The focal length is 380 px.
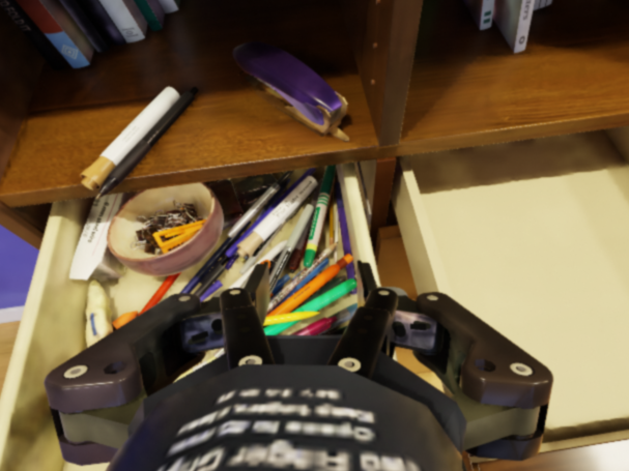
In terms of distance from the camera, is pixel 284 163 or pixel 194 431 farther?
pixel 284 163

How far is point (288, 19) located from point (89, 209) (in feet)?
1.001

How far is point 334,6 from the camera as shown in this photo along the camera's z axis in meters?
0.437

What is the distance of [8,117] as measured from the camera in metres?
0.358

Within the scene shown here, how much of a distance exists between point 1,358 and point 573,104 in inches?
71.09

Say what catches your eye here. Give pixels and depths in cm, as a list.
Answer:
- white marker [168,93]: 35.8 cm
- navy pen [203,272]: 40.3 cm
- dark book [86,24]: 39.6 cm

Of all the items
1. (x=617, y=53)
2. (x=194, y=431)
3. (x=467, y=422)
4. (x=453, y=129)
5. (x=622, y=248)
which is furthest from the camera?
(x=622, y=248)

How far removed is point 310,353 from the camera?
0.383 ft

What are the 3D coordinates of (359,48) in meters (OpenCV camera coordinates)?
(0.042, -0.176, 0.356)

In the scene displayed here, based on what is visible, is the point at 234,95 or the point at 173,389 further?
the point at 234,95

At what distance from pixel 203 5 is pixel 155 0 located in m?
0.052

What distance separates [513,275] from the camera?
0.388 meters

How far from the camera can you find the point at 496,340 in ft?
0.382

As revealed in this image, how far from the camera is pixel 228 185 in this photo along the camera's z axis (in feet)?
1.482

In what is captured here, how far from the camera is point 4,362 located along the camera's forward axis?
4.556 ft

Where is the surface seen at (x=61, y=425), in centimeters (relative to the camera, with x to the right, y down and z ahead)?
(-7.1, 5.4, 11.0)

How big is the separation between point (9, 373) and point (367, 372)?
331 millimetres

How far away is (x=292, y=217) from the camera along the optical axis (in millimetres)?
436
